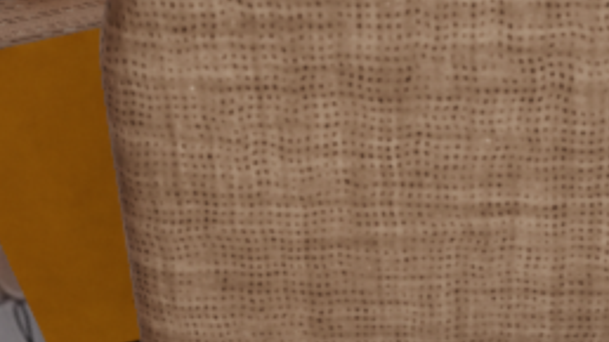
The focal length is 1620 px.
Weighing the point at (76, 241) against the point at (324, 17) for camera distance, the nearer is the point at (324, 17).
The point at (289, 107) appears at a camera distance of 127mm.
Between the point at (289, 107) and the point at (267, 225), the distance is 11mm.
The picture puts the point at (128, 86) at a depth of 128mm.
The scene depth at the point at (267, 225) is 132mm.
